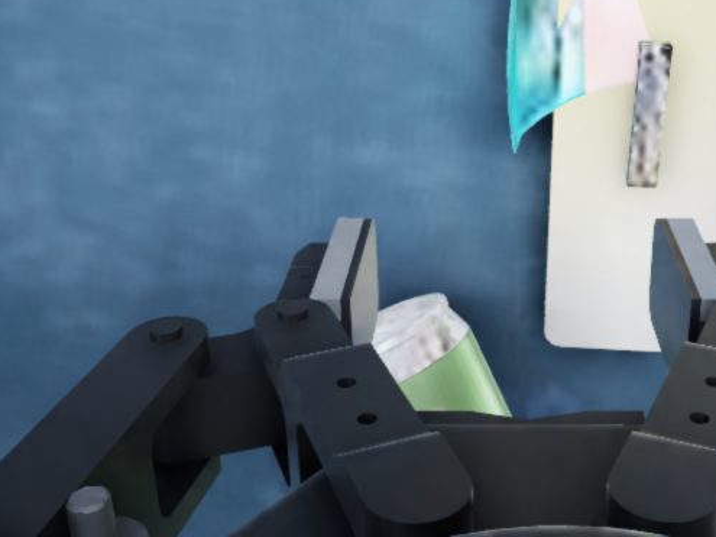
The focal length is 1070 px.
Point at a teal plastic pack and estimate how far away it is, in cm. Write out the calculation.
Pixel: (589, 34)
Opposite edges: (508, 32), (647, 32)
Apparent size = 647 - 508 = 139 px
True size ~ 3.6 cm
Depth = focal length * true size / apparent size = 1070 * 3.6 / 139 = 27.7 cm
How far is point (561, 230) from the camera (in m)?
0.303
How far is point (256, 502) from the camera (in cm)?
32.9
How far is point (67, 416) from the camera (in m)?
0.140
